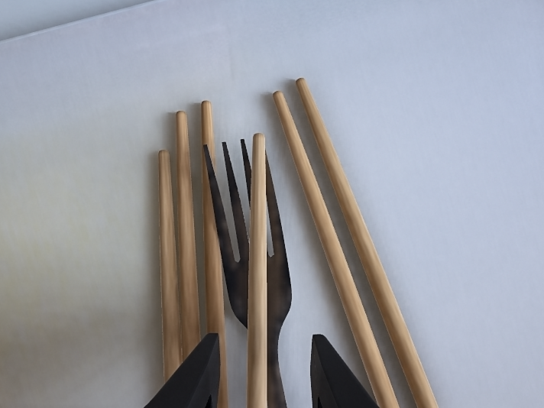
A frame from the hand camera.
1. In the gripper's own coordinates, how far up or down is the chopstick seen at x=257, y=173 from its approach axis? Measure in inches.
Up by 1.7 inches
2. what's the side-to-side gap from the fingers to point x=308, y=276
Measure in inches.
Right by 0.6 inches
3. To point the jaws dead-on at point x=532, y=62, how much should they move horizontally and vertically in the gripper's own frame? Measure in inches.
Right by 3.7 inches / up by 2.9 inches
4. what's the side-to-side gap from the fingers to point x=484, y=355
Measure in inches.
Right by 3.1 inches
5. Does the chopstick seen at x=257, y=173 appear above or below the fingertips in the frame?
Above
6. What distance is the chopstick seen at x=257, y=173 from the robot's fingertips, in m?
0.051 metres
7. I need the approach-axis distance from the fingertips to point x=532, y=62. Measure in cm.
6.0 centimetres
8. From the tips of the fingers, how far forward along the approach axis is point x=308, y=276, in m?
0.033 metres
